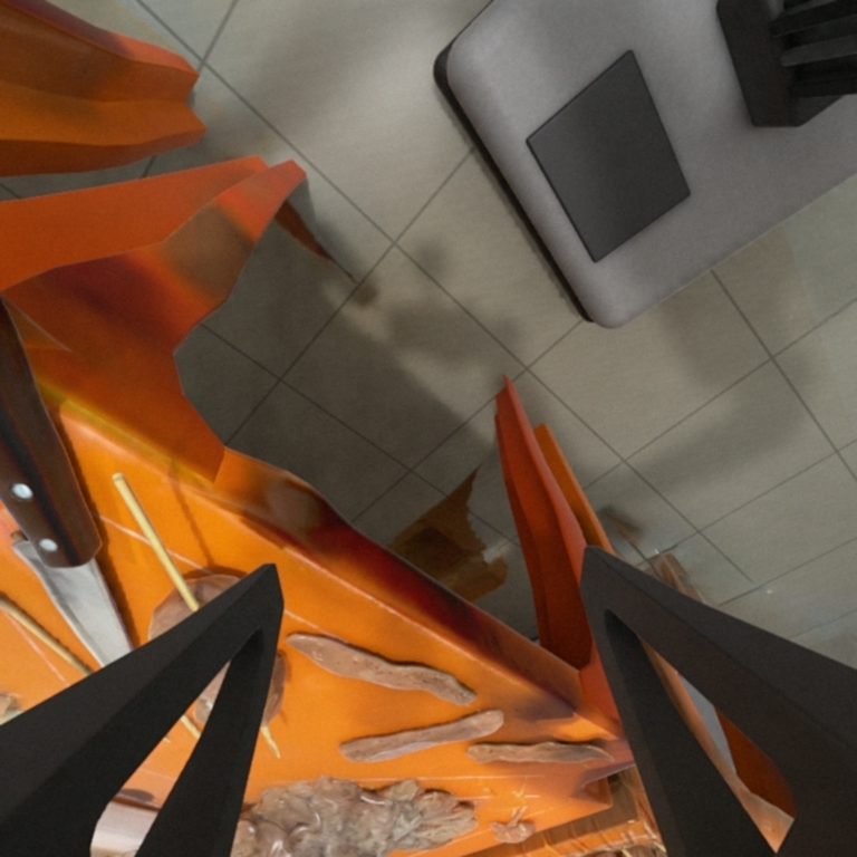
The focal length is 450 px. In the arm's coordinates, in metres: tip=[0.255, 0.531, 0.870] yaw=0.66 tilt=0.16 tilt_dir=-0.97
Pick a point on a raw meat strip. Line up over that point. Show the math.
Raw meat strip: pixel (561, 749)
Where the gripper would land: (415, 195)
Gap right in the picture ≈ 0.096 m
Gap up in the picture ≈ -0.317 m
Picture right, in the arm's axes = (cos(yaw), sin(yaw)) = (cos(0.66), sin(0.66)) = (0.790, 0.613)
Picture up, in the arm's axes = (-sin(yaw), cos(yaw)) = (-0.613, 0.790)
Move = gap right · picture right + gap up · picture up = 0.096 · (0.790, 0.613) + (-0.317) · (-0.613, 0.790) = (0.270, -0.192) m
Goal = tip + move = (0.255, 0.531) + (0.270, -0.192) = (0.525, 0.339) m
Distance to move = √(0.270² + (-0.192)²) = 0.331 m
Lined up before the move (within 0.02 m)? 0.331 ≥ 0.02, so no
